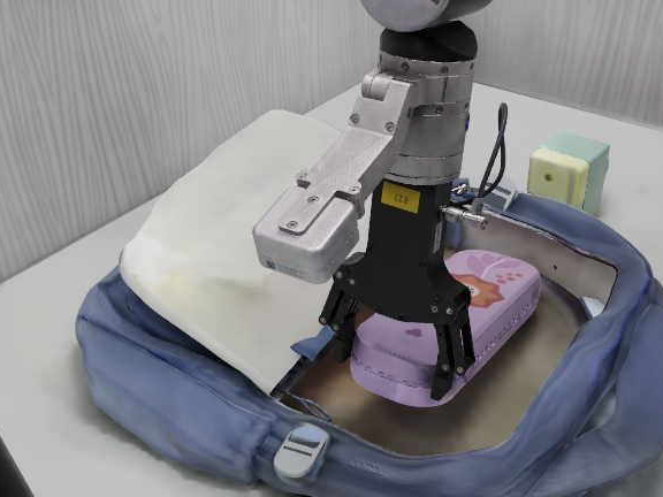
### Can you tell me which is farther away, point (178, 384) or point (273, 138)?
point (273, 138)

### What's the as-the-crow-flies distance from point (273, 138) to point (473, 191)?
roughly 19.8 centimetres

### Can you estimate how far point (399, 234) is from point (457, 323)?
roughly 6.7 centimetres

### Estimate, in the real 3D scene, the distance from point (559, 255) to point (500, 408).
roughly 18.1 centimetres

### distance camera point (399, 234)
roughly 55.9 centimetres

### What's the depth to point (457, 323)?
roughly 56.2 centimetres

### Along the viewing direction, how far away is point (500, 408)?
roughly 67.3 centimetres

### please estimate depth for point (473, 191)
roughly 84.4 centimetres

